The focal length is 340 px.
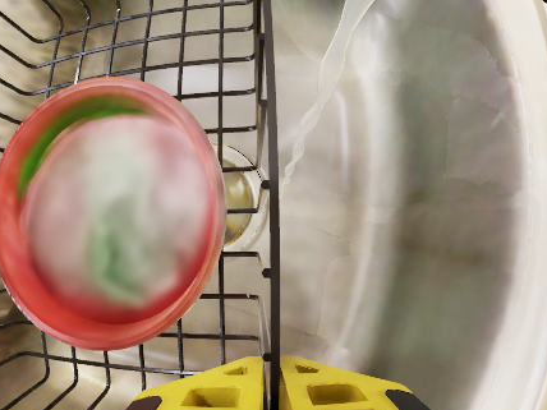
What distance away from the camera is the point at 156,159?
14.1 cm

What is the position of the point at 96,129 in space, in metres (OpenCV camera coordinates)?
(-0.082, -0.038, 0.142)

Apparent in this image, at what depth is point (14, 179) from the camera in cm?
12.9

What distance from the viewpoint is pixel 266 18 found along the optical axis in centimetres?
8.0

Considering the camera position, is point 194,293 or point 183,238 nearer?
point 194,293

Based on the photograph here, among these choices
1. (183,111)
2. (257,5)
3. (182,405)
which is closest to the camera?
(182,405)

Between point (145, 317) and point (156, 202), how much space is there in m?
0.05

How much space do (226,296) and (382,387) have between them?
0.11 metres

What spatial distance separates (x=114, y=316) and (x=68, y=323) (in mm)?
22

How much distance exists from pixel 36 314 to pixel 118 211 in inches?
2.39

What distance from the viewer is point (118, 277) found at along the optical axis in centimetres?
13.6

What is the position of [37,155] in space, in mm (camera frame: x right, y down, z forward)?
(-116, -28, 137)

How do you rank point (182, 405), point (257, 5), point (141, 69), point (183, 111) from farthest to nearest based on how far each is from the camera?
point (141, 69) > point (183, 111) > point (257, 5) > point (182, 405)

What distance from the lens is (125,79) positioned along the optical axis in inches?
4.85

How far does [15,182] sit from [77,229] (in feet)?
0.14

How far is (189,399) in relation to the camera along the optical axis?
0.196ft

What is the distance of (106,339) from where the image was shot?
11.7 centimetres

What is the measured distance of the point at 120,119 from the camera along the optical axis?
142mm

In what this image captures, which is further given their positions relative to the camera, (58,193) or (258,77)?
(58,193)

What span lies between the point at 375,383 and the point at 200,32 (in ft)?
0.61

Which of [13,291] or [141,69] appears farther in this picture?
[141,69]

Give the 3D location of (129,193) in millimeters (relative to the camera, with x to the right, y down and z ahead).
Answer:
(-64, -6, 140)

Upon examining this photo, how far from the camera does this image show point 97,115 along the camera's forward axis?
0.14 m
